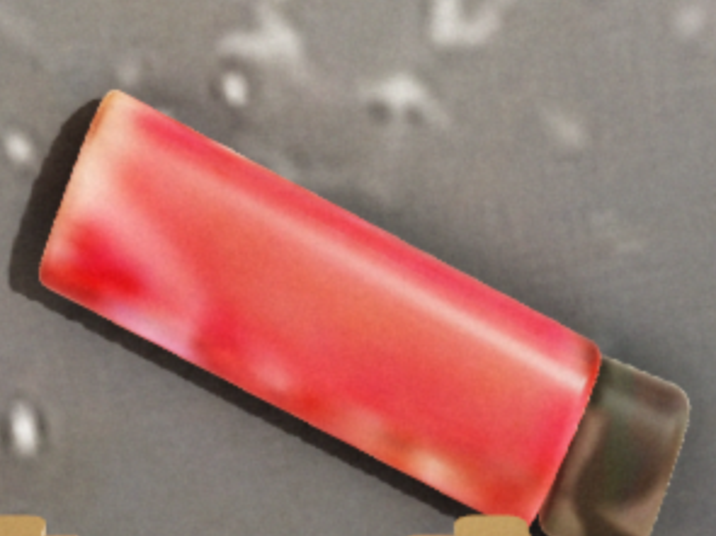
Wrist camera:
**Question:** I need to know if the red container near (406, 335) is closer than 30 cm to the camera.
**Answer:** Yes.

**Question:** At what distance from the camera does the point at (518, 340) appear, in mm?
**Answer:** It's roughly 233 mm from the lens.

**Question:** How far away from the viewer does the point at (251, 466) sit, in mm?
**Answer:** Depth: 252 mm.

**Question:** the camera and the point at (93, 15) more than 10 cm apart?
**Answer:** Yes.

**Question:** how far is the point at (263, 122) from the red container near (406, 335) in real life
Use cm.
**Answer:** roughly 3.1 cm

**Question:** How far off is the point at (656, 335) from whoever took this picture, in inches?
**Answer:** Depth: 9.6 in.

